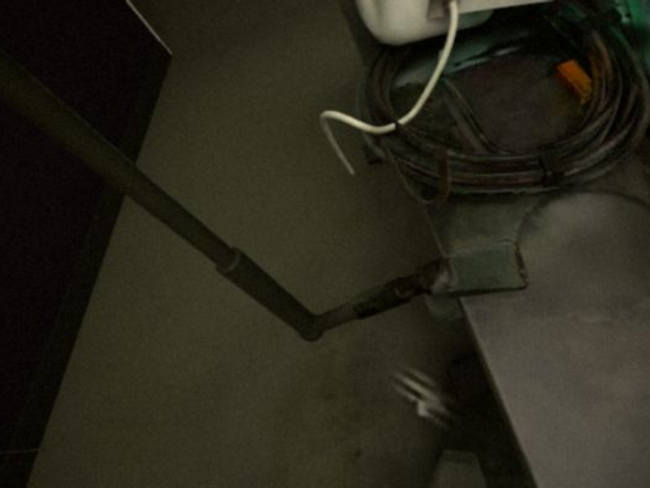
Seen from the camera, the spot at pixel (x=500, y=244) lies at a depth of 213 millimeters.
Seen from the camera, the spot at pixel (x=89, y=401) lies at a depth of 1207 millimeters.
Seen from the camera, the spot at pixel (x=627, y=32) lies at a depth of 240 millimeters.
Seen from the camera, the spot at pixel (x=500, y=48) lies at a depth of 288 millimeters.
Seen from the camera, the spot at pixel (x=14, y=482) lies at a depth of 1118 millimeters.
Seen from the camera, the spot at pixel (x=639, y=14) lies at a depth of 230 millimeters.
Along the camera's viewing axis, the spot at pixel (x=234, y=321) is 1139 millimeters out.
